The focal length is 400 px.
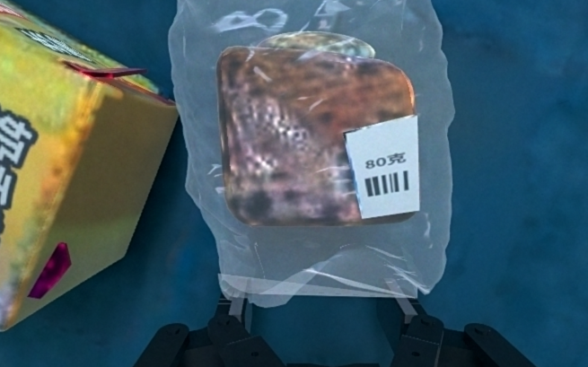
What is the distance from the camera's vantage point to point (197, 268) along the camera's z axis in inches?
8.19

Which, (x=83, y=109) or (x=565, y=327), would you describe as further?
(x=565, y=327)

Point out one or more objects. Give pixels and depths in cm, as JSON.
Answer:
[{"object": "bagged bread", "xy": [336, 10], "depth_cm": 13.1}]

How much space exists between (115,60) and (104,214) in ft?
0.243

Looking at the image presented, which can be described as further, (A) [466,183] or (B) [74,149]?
(A) [466,183]

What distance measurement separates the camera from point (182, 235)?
0.670 feet

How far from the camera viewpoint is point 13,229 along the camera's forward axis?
13.2 cm

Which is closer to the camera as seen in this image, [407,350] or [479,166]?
[407,350]

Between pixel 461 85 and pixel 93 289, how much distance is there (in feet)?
0.701

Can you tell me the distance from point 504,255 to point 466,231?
25 mm

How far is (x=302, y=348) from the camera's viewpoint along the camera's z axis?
0.721 feet

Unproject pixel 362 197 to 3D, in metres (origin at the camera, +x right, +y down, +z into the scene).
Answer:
(0.023, 0.005, 0.139)

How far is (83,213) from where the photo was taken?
0.149 meters

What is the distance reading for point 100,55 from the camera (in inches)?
7.19

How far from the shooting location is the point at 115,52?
0.185 m

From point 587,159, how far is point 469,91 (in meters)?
0.070

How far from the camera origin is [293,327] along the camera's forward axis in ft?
0.712

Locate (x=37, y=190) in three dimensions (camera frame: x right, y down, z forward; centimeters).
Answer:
(-8.5, 0.3, 12.9)
